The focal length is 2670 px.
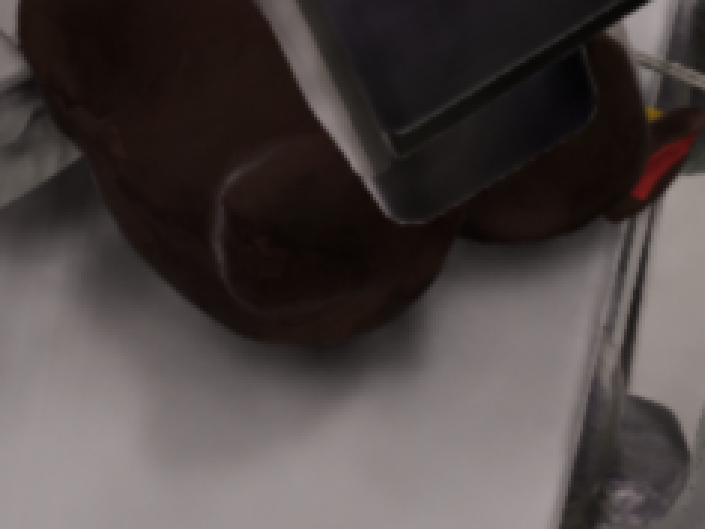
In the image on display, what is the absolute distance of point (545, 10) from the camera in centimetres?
18.4

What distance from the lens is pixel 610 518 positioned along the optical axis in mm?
350

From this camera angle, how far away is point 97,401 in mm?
306

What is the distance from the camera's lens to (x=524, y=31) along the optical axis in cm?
18.5

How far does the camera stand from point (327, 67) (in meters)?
0.179

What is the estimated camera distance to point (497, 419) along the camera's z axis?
306 mm

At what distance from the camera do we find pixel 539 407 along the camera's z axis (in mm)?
307

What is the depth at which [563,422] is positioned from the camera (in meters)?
0.306
